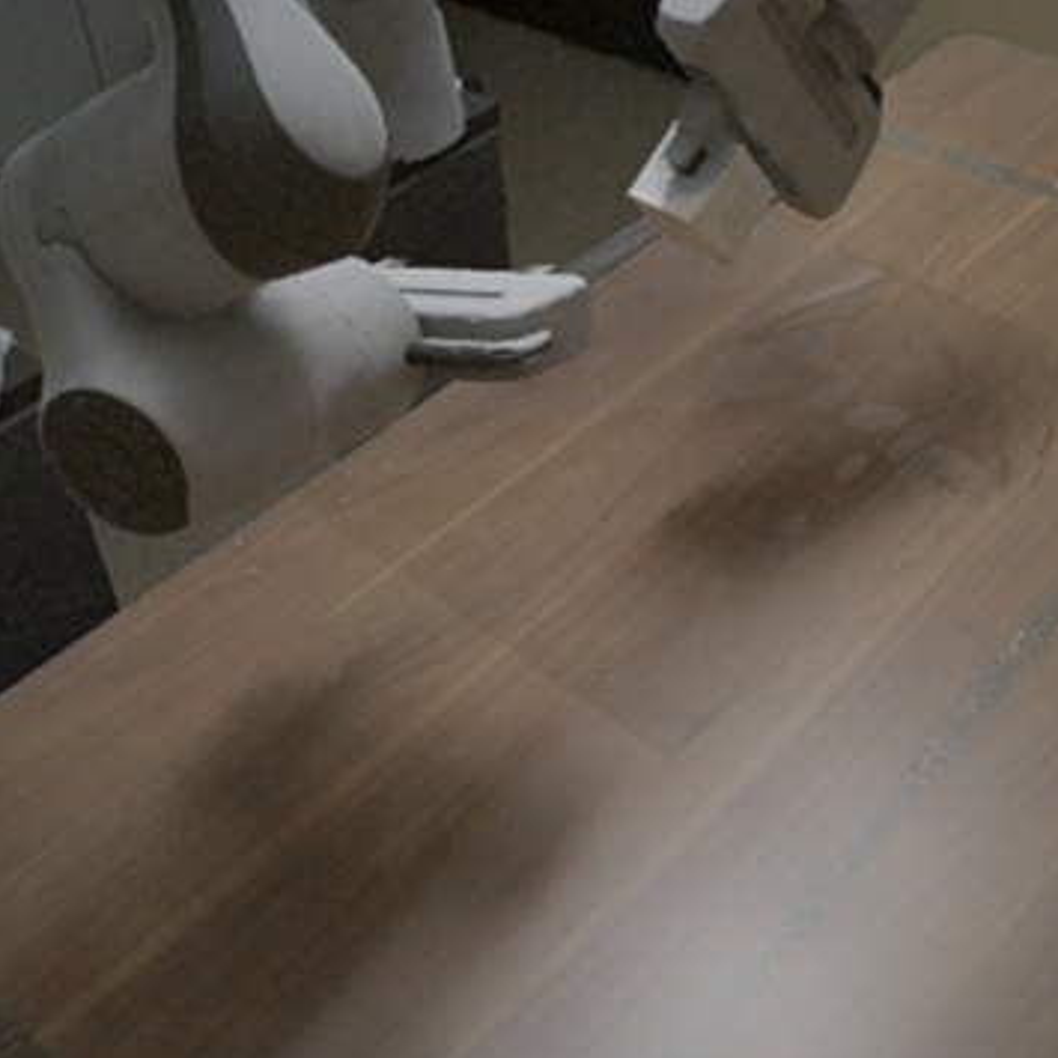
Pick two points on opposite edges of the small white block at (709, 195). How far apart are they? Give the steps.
True size ~ 7.4 cm
Edges: (651, 158), (756, 225)
Apparent size = sqrt((756 - 651)**2 + (225 - 158)**2) = 125 px
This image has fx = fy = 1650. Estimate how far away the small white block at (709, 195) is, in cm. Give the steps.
Depth = focal length * true size / apparent size = 1650 * 7.4 / 125 = 97.7 cm
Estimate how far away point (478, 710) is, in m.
0.979
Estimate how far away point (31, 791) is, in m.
0.947
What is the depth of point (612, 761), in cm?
94.7
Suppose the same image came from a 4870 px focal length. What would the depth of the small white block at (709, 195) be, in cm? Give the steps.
Depth = focal length * true size / apparent size = 4870 * 7.4 / 125 = 288.3 cm
